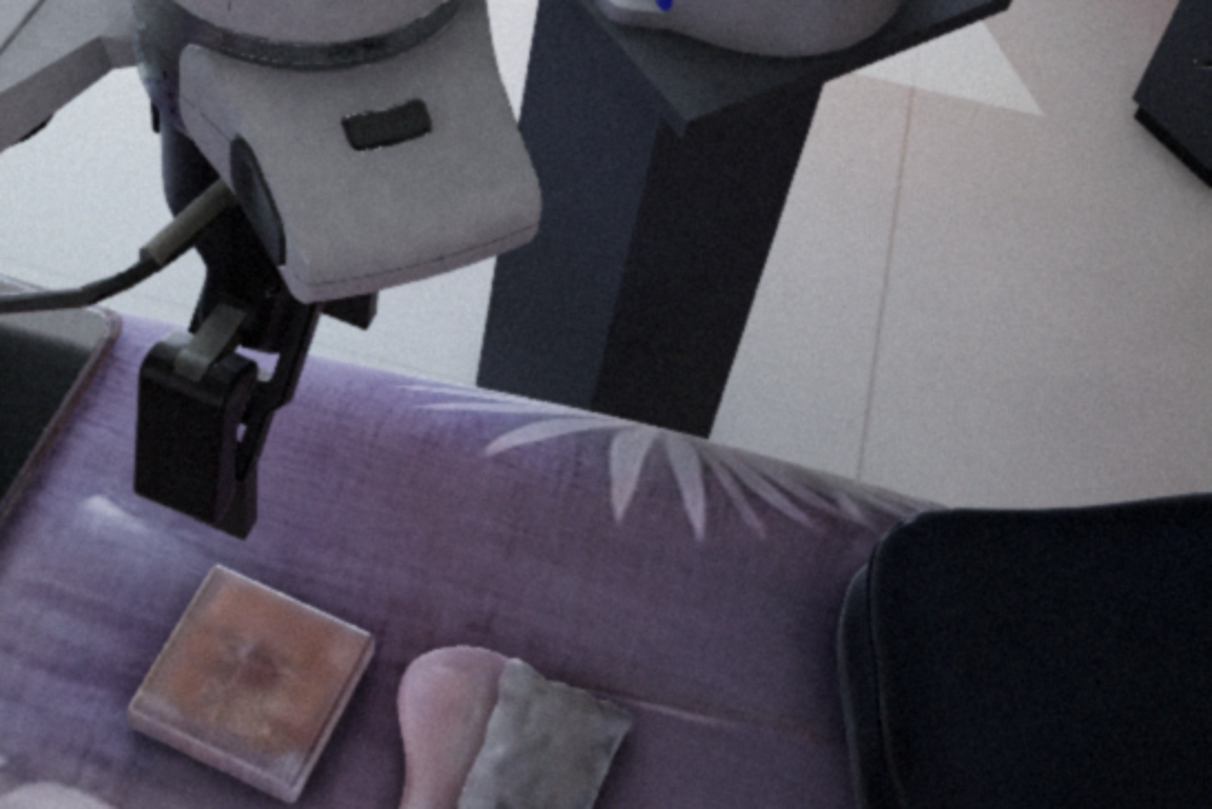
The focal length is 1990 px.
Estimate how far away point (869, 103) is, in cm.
158.5
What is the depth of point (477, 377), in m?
1.354
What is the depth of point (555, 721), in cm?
71.0
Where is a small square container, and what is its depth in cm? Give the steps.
Pixel: (211, 694)
Endpoints: (168, 639), (336, 723)
Apparent size = √((336 - 168)² + (723 - 639)²) = 188 px
Physical size ≈ 6.9 cm
Distance from the camera = focal length × physical size / apparent size = 1990 × 6.9 / 188 = 73.0 cm
